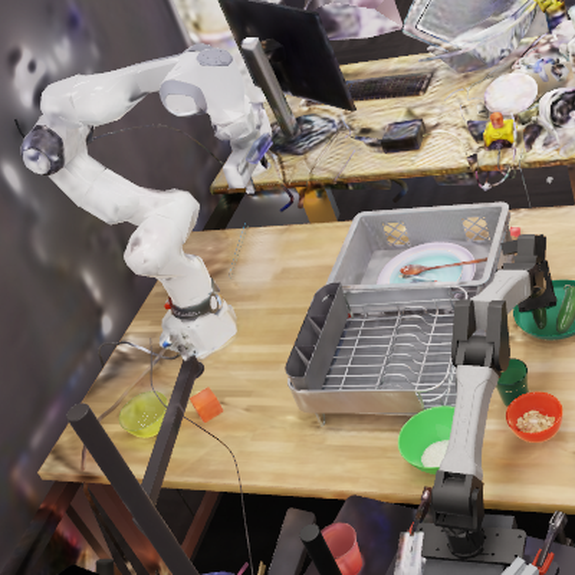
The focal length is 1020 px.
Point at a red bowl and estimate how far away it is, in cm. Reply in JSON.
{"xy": [542, 404], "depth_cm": 203.1}
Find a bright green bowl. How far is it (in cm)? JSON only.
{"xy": [431, 427], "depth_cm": 207.4}
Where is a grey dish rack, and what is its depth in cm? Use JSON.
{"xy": [397, 347], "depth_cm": 229.7}
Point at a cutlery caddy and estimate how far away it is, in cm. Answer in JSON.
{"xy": [305, 375], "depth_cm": 214.1}
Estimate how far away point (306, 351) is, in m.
2.224
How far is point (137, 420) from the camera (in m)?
2.428
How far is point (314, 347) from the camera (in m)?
2.208
